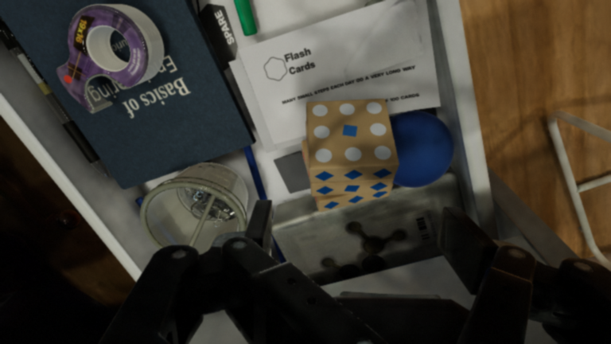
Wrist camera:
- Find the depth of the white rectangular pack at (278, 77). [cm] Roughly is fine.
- 25 centimetres
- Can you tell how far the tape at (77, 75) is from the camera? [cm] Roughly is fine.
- 23 centimetres
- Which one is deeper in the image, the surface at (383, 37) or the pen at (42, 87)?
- the pen at (42, 87)
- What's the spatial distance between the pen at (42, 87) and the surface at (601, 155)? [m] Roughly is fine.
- 1.10 metres
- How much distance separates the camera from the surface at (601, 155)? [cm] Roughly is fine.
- 83 centimetres
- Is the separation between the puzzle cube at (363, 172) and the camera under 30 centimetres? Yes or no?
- yes
